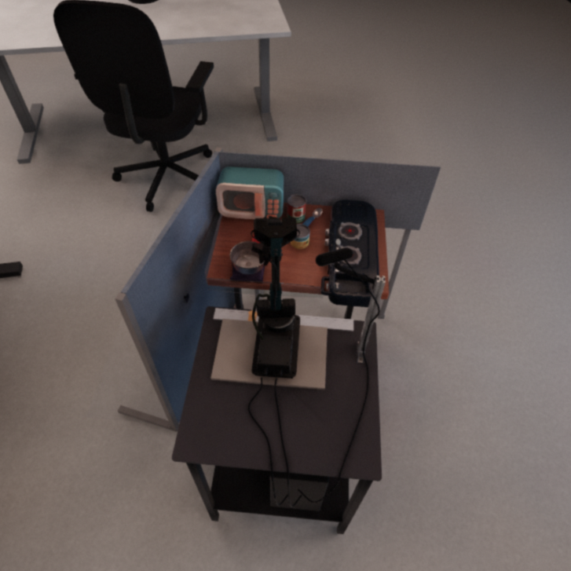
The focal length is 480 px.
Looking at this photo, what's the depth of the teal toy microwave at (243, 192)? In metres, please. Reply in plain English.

It's roughly 1.64 m from the lens.

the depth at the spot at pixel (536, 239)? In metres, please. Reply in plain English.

It's 2.70 m away.

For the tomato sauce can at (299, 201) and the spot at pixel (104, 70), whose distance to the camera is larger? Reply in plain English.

It would be the spot at pixel (104, 70).

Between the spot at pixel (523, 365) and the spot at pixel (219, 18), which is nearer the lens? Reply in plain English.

That would be the spot at pixel (523, 365).

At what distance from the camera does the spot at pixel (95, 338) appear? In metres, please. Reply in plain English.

It's roughly 2.24 m from the lens.

